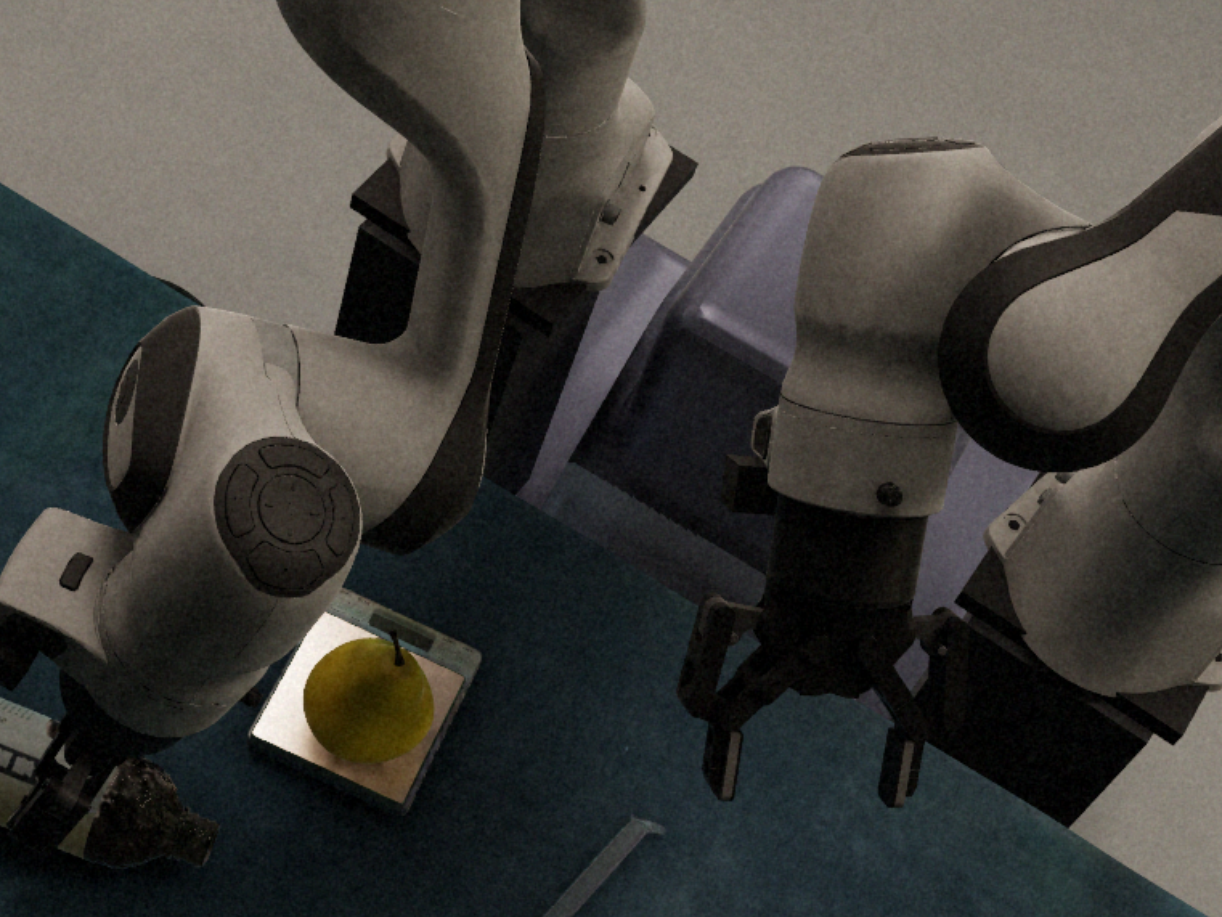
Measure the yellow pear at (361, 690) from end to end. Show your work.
Physical size ≈ 7.3 cm
Endpoints: (339, 645), (395, 757)
Size in pixels = √((395 - 339)² + (757 - 645)²) = 125 px
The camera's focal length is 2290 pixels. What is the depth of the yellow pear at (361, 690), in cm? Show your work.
Distance from the camera = focal length · physical size / size in pixels = 2290 · 7.3 / 125 = 133.7 cm
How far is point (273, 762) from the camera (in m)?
1.36
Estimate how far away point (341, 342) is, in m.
1.10
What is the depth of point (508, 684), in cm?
142.0
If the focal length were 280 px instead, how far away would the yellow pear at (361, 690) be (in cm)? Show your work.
Distance from the camera = focal length · physical size / size in pixels = 280 · 7.3 / 125 = 16.4 cm
